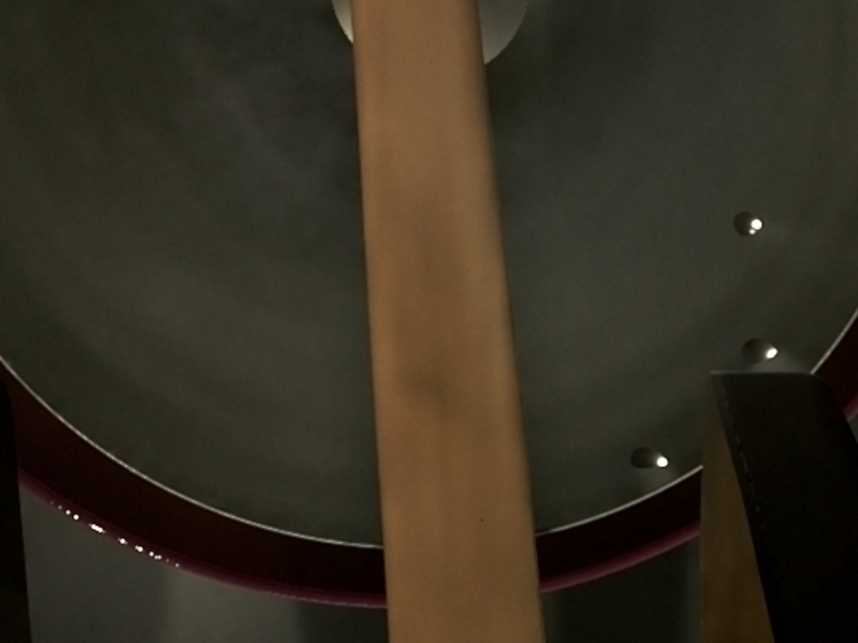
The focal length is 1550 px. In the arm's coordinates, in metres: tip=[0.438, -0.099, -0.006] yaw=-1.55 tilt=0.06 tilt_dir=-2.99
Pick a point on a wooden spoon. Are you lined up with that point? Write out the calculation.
Wooden spoon: at (453, 578)
Spot straight below the gripper: (472, 156)
Offset right in the picture: about -0.003 m
Offset up in the picture: about -0.057 m
Picture right, in the arm's axes = (cos(yaw), sin(yaw)) = (cos(-1.55), sin(-1.55)) = (0.021, -1.000)
Picture up, in the arm's axes = (-sin(yaw), cos(yaw)) = (1.000, 0.021)
Move = offset right * picture right + offset up * picture up = -0.003 * (0.021, -1.000) + (-0.057) * (1.000, 0.021) = (-0.057, 0.002) m
Goal = tip + move = (0.438, -0.099) + (-0.057, 0.002) = (0.381, -0.097) m
Distance to move = sqrt((-0.057)^2 + 0.002^2) = 0.057 m
Lined up (within 0.02 m)? 0.057 >= 0.02, so no
